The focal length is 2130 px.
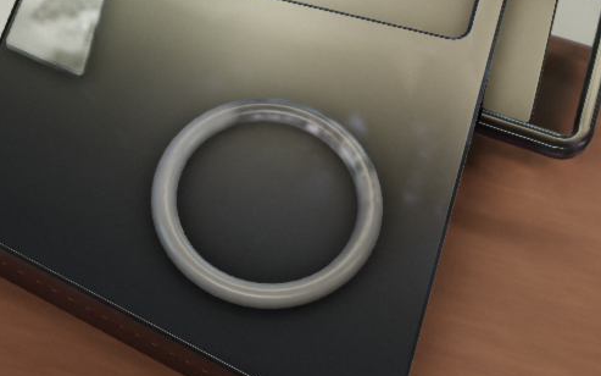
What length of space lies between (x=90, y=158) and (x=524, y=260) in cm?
16.9

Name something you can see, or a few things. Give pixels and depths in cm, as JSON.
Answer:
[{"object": "black case", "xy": [302, 186], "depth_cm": 75.9}]

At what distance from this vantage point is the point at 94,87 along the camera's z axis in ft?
2.53

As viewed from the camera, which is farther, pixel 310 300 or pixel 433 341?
pixel 433 341

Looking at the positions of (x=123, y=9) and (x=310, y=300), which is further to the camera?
(x=123, y=9)

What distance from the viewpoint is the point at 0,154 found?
29.82 inches

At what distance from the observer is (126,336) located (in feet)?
2.52

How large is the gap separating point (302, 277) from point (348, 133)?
0.06 m

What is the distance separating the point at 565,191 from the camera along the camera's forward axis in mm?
816

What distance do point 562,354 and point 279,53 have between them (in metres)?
0.15

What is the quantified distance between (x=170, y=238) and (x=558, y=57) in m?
0.19

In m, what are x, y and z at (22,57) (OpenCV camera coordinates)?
(-0.101, -0.047, 0.775)

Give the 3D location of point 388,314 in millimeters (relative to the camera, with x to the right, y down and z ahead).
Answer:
(30, 44, 739)

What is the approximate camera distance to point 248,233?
75.0 centimetres

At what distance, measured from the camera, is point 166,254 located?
0.74 m

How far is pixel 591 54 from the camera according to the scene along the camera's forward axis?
80.0 centimetres

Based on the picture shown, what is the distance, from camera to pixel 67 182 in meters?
0.75
